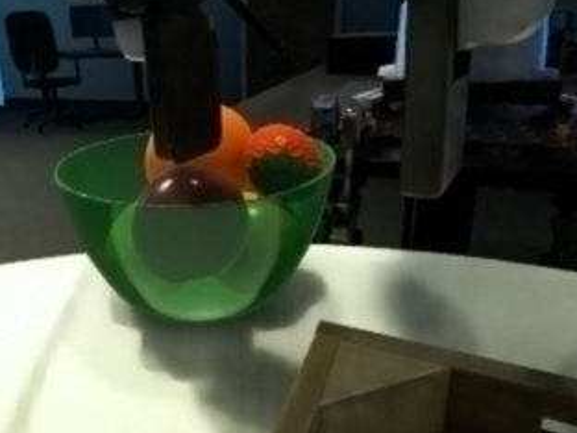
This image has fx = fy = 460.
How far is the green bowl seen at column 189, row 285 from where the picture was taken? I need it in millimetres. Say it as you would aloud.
two hundred seven millimetres
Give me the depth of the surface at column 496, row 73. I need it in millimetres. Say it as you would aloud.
five hundred two millimetres
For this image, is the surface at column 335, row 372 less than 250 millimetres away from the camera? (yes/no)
yes
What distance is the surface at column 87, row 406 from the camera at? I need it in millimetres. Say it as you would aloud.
one hundred ninety-five millimetres
